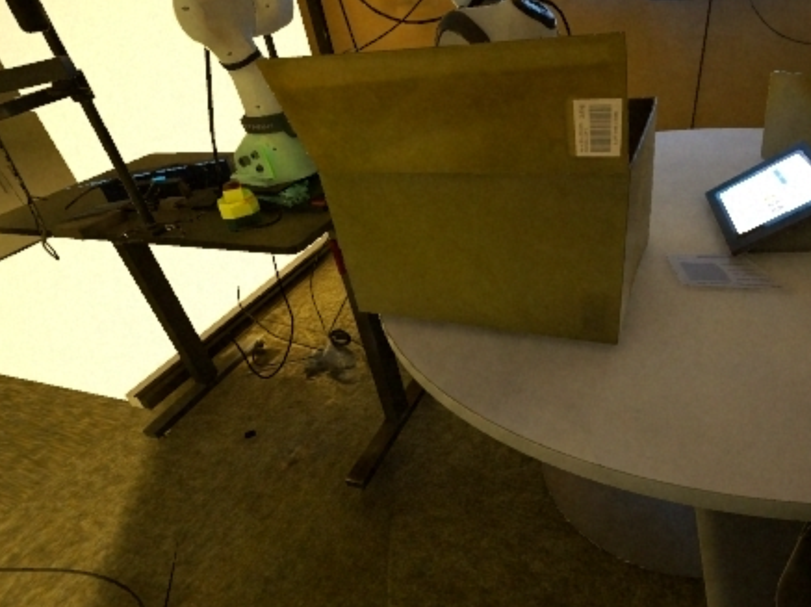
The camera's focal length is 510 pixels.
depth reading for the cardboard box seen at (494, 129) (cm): 62
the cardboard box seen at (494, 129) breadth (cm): 51
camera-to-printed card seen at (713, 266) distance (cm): 92
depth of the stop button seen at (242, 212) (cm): 108
